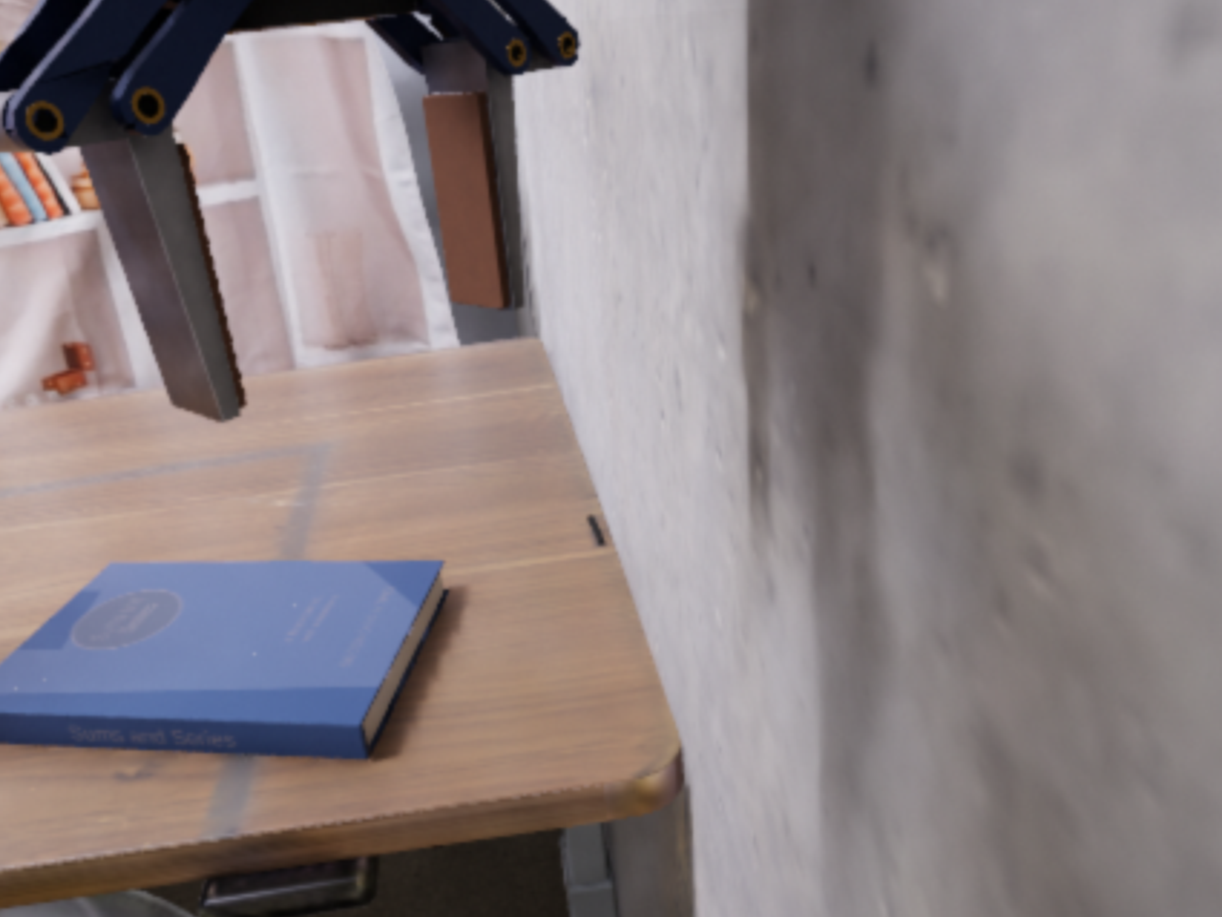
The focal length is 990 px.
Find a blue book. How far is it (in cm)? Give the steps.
Location: (355, 622)
Edges: (2, 659), (416, 659)
Size in the image = 416 - 2 = 414 px
Physical size ≈ 25.0 cm
Distance from the camera = focal length × physical size / size in the image = 990 × 25.0 / 414 = 59.8 cm
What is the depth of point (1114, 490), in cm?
12.3
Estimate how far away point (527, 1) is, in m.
0.232
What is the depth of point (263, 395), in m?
1.070
